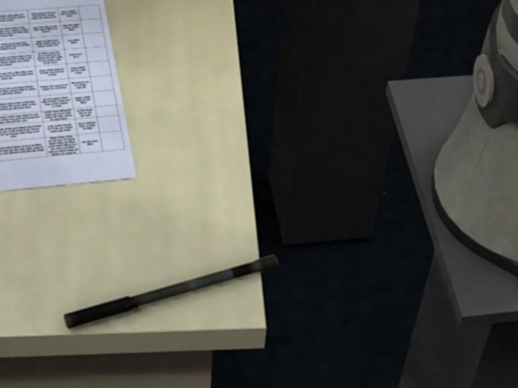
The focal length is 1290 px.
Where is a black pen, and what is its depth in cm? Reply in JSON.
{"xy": [165, 292], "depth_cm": 86.0}
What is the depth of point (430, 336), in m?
1.158
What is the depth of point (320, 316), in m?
1.795
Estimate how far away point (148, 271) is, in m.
0.880
